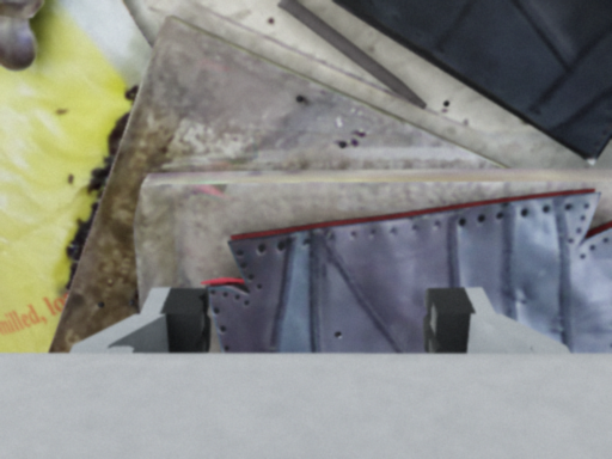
The estimated depth of the dark metal punch seen at (403, 91) from the camera is 35.6 centimeters.
The estimated depth of the spot at pixel (124, 259) from the camera is 37.8 centimeters.
The estimated depth of the flat rectangular slab seen at (269, 102) from the camera is 34.7 centimeters.
